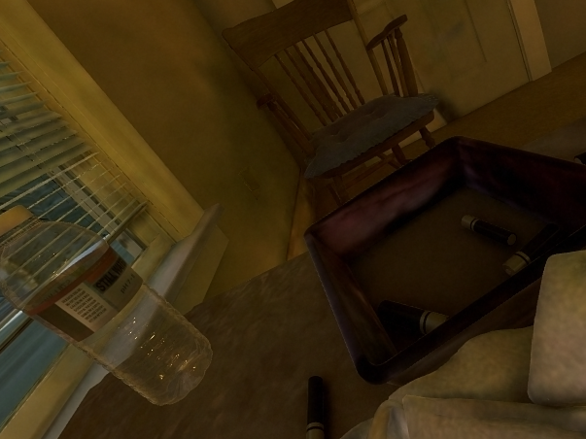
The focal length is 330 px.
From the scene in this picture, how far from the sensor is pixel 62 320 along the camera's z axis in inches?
10.20

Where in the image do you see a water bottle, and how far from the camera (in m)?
(161,352), 0.289 m

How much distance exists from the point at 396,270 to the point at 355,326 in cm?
8.9

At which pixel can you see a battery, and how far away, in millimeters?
(543,239), 187 millimeters

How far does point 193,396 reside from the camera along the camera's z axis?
0.998ft

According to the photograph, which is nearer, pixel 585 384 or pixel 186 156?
pixel 585 384

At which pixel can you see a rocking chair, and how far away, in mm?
(302, 14), 1242 mm

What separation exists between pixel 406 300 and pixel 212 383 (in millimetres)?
181

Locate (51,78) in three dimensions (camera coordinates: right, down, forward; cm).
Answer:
(-43.4, -26.9, 67.2)

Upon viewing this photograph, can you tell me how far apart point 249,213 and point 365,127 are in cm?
49.4

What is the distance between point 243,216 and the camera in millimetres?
1133

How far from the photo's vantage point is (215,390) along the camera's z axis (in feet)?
0.96

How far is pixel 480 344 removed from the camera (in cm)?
13.5

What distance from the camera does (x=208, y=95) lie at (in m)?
1.30

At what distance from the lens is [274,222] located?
1.33 metres

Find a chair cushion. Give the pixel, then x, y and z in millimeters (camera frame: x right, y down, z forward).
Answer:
(358,132), at (233, -300, 1078)

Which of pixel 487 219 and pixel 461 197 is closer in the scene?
pixel 487 219

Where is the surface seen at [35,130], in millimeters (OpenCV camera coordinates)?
(-421, -156, 621)

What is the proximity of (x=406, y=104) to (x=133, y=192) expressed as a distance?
0.83 m

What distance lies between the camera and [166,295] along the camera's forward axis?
0.64 m

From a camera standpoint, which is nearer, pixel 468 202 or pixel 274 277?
pixel 468 202
